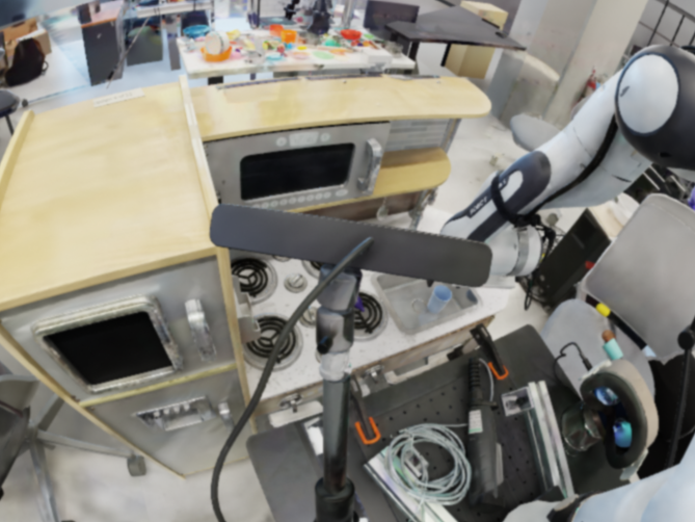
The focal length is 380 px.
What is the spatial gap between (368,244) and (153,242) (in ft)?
0.763

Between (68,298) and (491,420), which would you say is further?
(491,420)

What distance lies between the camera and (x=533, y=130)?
203.9 cm

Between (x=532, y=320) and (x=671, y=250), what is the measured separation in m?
0.852

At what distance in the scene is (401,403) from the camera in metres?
0.580

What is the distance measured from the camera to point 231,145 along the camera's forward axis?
51.9 cm

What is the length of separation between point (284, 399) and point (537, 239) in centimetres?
55.3

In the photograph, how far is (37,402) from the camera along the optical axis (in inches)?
39.85

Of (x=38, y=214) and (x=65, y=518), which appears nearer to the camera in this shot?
(x=38, y=214)

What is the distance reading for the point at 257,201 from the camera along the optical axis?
2.052 feet

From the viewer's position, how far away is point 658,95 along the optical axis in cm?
20.3

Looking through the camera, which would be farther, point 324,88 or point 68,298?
point 324,88

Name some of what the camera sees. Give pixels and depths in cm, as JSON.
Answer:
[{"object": "headset", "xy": [618, 428], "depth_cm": 49.0}, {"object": "black cylinder", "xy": [480, 437], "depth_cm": 51.3}]

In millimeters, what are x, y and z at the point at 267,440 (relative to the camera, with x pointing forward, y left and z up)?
(508, 116, -259)

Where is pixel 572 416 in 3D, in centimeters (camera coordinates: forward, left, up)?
(56.5, -40.2, -27.5)

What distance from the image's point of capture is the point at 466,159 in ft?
8.024

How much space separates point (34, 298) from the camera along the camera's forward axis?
27.6 centimetres

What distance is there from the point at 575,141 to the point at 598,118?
4.6cm
